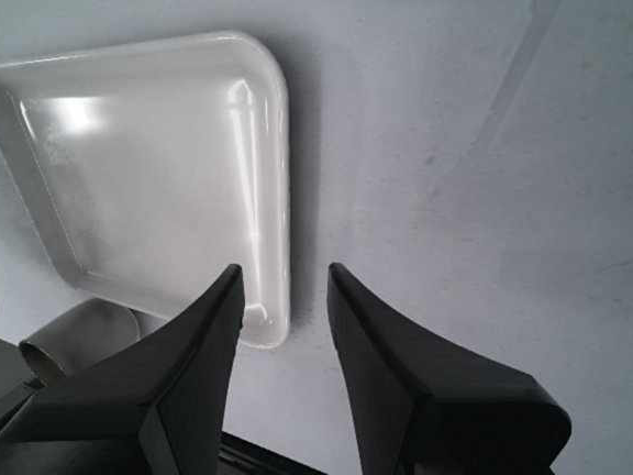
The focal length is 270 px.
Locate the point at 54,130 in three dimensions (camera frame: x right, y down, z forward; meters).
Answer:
(-0.206, -0.084, 0.184)

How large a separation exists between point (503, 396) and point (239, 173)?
5.97 inches

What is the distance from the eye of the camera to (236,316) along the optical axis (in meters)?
0.095

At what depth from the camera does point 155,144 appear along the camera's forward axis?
0.165 meters

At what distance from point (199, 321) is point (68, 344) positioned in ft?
0.779

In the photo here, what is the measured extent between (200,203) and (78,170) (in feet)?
0.390

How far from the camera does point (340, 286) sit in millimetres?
88

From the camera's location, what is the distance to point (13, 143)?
190mm

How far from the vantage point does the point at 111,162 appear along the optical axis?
0.595 ft

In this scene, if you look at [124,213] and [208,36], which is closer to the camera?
[208,36]

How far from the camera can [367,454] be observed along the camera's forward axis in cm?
6.7

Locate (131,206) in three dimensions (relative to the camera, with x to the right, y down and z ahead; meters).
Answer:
(-0.148, -0.025, 0.194)

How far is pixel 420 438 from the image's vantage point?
0.146 feet

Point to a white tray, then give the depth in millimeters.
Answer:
(109, 166), 184 millimeters

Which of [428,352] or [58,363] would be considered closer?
[428,352]

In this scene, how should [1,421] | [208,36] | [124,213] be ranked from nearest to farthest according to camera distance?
[208,36]
[124,213]
[1,421]

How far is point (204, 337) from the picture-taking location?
6.1 cm

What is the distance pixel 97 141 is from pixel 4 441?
214mm
